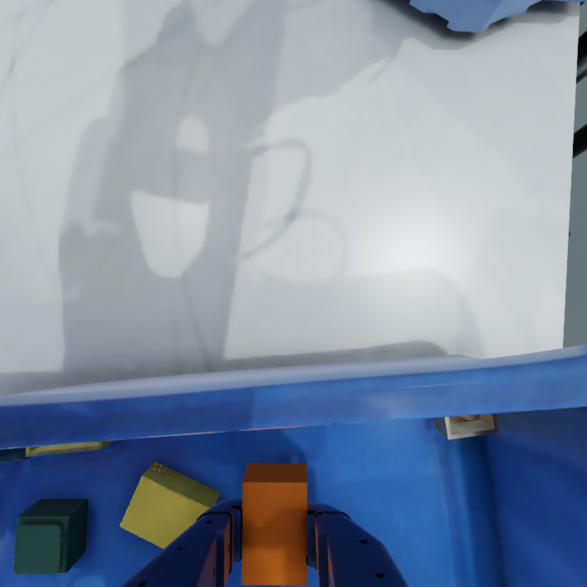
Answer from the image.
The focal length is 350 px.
**Homework: in the wrist camera image, how far above or below the gripper axis is the green toy brick near 36,530 in meters? Number only. Use signs: + is down.**
0.011

**L/R offset to the green toy brick near 36,530 from the tips in meters? Number only. Positive means right.**
-0.077

**At what distance from the camera does the green toy brick near 36,530 appear in meters? Number only.**
0.103

